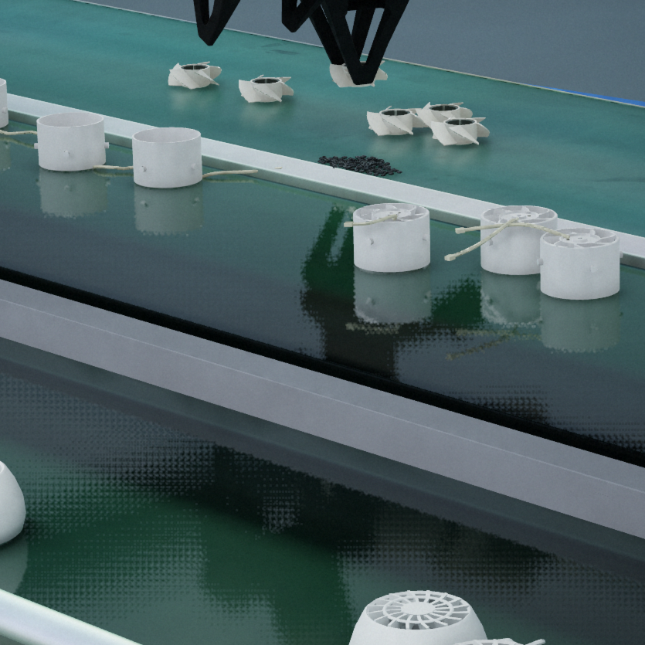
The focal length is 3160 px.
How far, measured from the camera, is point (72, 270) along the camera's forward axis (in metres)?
2.08

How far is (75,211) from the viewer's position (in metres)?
2.23

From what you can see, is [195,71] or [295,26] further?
[195,71]

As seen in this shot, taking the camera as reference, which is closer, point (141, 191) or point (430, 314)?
point (430, 314)

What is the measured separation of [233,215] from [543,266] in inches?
11.62

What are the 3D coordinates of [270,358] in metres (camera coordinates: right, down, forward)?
(-0.031, 0.021, 1.905)

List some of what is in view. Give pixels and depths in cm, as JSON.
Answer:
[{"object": "white fan housing", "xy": [152, 155], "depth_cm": 227.6}, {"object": "white fan blade", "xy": [456, 136], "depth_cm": 236.2}]

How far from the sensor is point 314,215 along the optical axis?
2.20 m

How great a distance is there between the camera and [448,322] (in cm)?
193.9

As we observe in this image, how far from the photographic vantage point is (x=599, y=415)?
1.76m

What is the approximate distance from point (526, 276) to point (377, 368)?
214 millimetres

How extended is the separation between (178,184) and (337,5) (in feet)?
0.62

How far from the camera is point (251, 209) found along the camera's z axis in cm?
221.7

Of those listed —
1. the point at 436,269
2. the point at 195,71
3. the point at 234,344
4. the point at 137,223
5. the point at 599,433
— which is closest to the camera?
the point at 599,433

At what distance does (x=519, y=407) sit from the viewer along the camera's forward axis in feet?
5.83

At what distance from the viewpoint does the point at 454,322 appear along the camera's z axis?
6.361ft

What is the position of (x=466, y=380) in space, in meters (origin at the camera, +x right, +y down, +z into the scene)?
(0.083, 0.034, 1.826)
